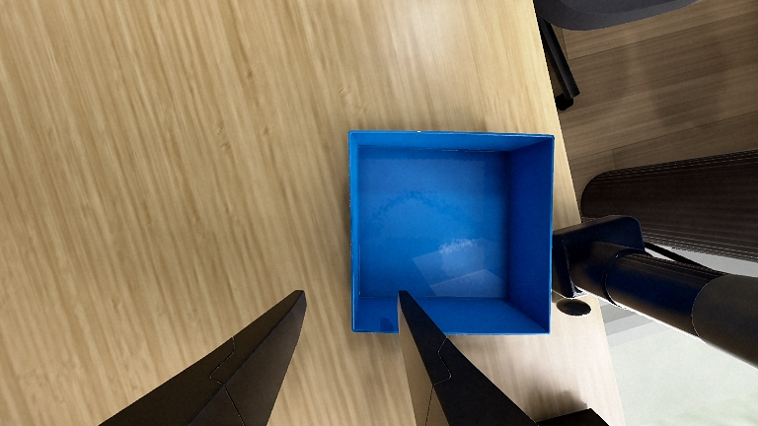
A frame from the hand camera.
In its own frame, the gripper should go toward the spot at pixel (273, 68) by 6 centimetres to the left and 9 centimetres up.
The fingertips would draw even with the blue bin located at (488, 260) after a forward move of 6 centimetres.
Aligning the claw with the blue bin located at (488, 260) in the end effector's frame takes 9 centimetres to the right and 3 centimetres down.
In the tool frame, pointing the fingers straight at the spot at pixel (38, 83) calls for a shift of 21 centimetres to the left and 8 centimetres up.
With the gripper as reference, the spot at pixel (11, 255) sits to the left.
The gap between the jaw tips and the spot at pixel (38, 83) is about 25 centimetres.
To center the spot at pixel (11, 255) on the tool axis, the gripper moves 24 centimetres to the left and 2 centimetres down.
